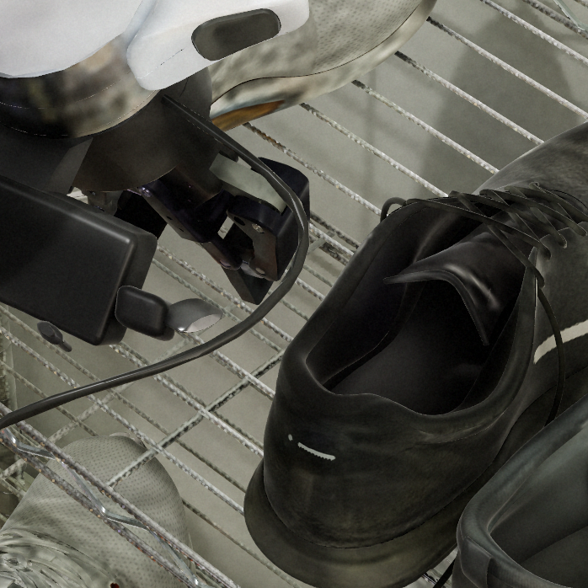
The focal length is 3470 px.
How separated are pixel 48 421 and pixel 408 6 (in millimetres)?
882

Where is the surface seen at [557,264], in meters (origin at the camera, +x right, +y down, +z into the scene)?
(0.116, -0.013, 1.533)

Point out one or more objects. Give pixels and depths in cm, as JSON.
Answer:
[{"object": "dark sneaker", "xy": [576, 542], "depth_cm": 151.4}, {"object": "metal wire shoe rack", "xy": [9, 481], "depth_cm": 255.7}]

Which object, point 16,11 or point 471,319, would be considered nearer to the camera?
point 16,11

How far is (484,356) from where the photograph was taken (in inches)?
62.26

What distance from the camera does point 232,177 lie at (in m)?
1.32

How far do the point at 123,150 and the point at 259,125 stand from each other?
2.824ft

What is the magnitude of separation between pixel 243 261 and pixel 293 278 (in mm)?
158

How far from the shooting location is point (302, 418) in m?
1.45

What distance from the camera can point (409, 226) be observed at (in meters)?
1.51

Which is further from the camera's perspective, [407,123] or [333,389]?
[407,123]

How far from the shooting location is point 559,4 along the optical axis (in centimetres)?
179.4

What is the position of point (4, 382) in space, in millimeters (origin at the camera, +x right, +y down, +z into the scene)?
(-207, 63, 2480)

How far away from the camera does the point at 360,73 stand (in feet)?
5.67

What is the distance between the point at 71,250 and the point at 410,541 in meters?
0.32

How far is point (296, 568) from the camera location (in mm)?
1498

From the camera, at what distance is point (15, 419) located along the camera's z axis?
3.991ft

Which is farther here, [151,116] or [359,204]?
[359,204]
